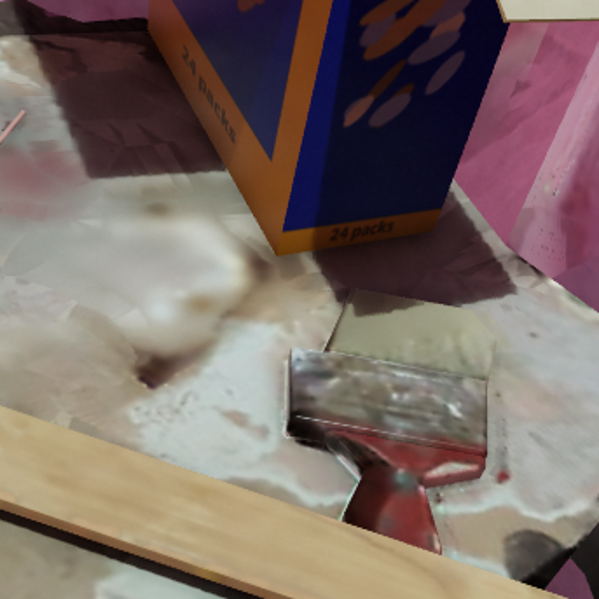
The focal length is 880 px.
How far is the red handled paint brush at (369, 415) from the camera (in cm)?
38.0
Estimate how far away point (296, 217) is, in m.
0.433
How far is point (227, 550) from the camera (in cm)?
31.0
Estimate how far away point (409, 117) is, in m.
0.421
